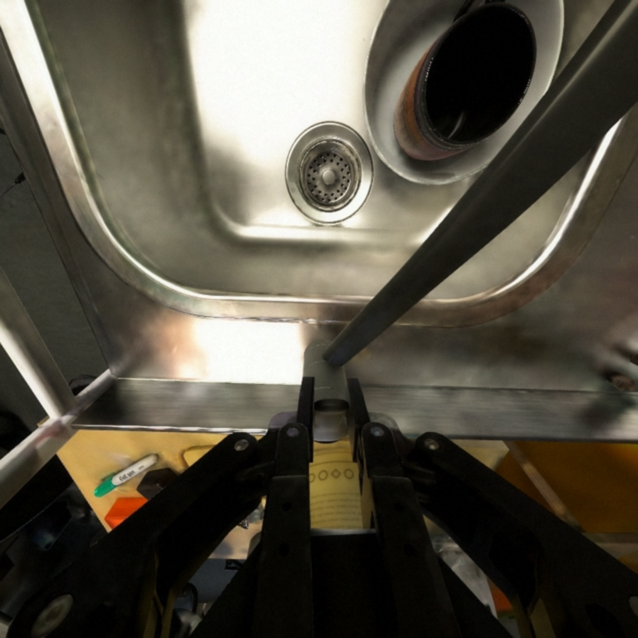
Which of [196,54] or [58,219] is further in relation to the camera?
[196,54]

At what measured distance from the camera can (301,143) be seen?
1.005 feet

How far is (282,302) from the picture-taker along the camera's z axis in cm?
24.4

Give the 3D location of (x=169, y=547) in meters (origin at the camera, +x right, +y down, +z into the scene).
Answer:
(-0.044, 0.067, 0.070)

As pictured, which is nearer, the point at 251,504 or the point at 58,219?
the point at 251,504

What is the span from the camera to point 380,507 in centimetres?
6.1

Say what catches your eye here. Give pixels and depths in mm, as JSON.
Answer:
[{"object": "faucet", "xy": [601, 95], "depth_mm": 71}, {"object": "sink strainer", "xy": [336, 183], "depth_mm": 350}]

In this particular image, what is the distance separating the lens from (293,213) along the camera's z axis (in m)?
0.343

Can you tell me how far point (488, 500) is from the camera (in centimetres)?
6.7

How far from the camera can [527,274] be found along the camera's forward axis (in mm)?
233

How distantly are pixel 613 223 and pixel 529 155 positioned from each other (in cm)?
23.3

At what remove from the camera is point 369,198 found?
335 mm

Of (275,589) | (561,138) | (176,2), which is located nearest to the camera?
(275,589)

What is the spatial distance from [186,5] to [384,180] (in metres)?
0.276

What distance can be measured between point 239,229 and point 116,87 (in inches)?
6.61

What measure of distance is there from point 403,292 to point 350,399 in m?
0.069

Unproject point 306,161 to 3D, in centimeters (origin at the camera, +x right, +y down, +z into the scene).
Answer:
(-1.7, -21.8, 33.1)

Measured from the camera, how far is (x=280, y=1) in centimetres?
24.9
